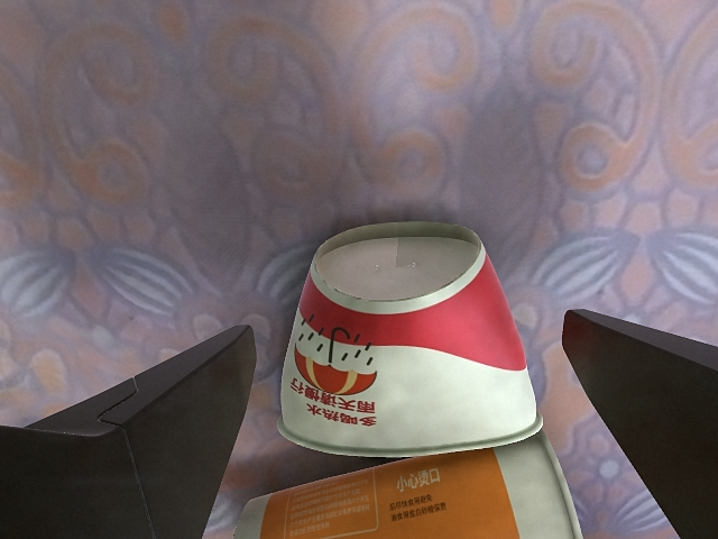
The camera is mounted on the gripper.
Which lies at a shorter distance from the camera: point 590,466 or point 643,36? Point 643,36
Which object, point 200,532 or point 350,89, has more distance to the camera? Point 350,89
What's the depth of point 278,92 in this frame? 142 millimetres
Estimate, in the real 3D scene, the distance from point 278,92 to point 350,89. 24 millimetres
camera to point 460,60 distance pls 139 millimetres
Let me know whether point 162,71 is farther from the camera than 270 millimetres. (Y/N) N
